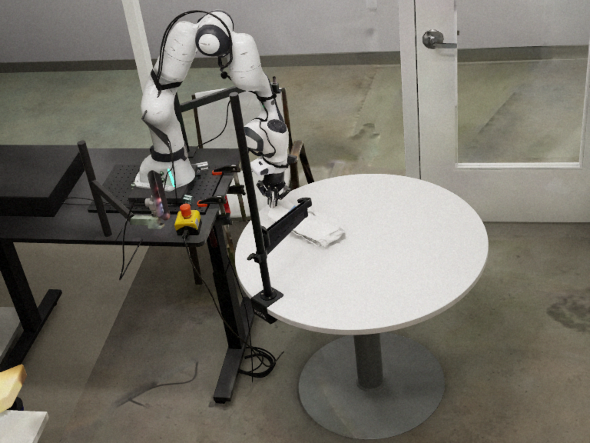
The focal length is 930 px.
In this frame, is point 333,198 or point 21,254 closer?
point 333,198

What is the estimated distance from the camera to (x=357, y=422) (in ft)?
11.677

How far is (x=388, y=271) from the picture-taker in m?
3.173

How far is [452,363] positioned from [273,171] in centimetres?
115.1

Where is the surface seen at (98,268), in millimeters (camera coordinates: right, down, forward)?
(-959, 231, 4536)

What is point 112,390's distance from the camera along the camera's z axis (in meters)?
3.848

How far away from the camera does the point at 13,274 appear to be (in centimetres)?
392.1

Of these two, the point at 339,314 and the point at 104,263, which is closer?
the point at 339,314

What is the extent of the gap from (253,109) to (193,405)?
1.359 metres

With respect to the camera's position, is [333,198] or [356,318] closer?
[356,318]

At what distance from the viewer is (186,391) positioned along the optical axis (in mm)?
3795

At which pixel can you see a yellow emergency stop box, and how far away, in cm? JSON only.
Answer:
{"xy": [190, 224], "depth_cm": 319.0}

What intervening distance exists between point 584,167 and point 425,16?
40.78 inches

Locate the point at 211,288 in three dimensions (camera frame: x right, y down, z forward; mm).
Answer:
(-388, 313, 4318)

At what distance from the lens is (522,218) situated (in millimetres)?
4468

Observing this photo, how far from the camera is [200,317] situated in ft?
13.657

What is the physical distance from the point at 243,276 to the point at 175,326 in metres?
0.996

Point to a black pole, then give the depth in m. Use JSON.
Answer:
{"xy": [254, 208], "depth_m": 2.908}

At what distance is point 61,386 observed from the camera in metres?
3.898
